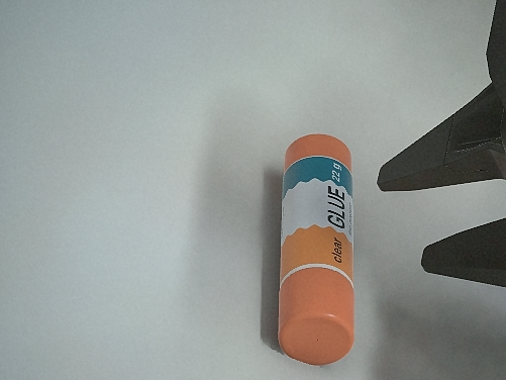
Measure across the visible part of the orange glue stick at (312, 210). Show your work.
True size ≈ 2.8 cm
Opposite edges: (282, 210), (353, 210)
Size in pixels = 353 − 282 = 71 px
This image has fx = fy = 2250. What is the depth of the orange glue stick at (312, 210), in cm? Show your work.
Depth = focal length × true size / size in pixels = 2250 × 2.8 / 71 = 88.7 cm
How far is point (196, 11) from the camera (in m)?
0.972
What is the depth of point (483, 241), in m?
0.872
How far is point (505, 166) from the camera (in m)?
0.803
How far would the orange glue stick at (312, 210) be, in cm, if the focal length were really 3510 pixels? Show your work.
Depth = focal length × true size / size in pixels = 3510 × 2.8 / 71 = 138.4 cm
